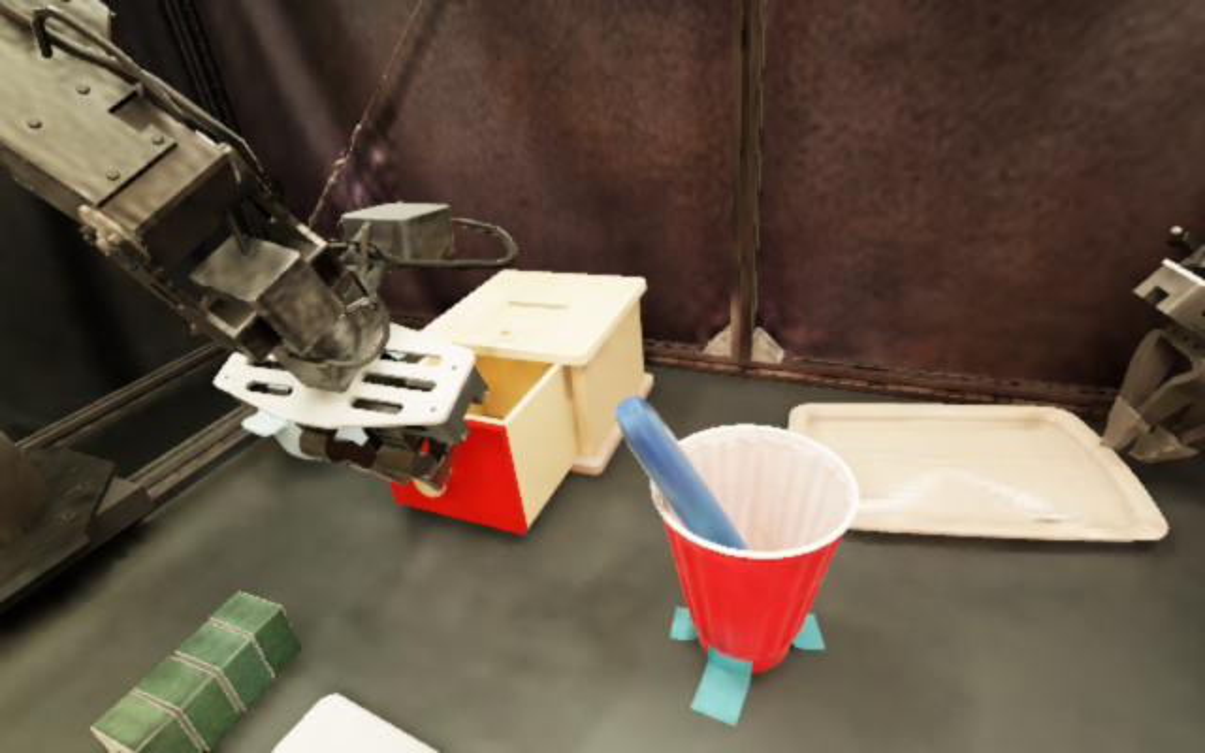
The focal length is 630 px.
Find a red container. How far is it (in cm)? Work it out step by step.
Position in the image: (755, 465)
Edges: (746, 425), (777, 662)
Span in the image = √((777 - 746)² + (662 - 425)²) = 239 px
Real span ≈ 12.6 cm
Distance = focal length · real span / span in the image = 630 · 12.6 / 239 = 33.2 cm
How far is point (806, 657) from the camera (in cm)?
34.8
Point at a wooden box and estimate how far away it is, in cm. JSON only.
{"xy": [511, 326], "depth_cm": 49.7}
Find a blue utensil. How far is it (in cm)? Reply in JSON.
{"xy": [646, 430], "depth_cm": 28.9}
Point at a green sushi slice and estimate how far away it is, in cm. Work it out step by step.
Position in the image: (245, 663)
Edges: (197, 630), (266, 690)
Span in the image = √((266 - 197)² + (690 - 630)²) = 91 px
Real span ≈ 5.1 cm
Distance = focal length · real span / span in the image = 630 · 5.1 / 91 = 35.3 cm
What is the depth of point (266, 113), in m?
0.712
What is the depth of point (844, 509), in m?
0.301
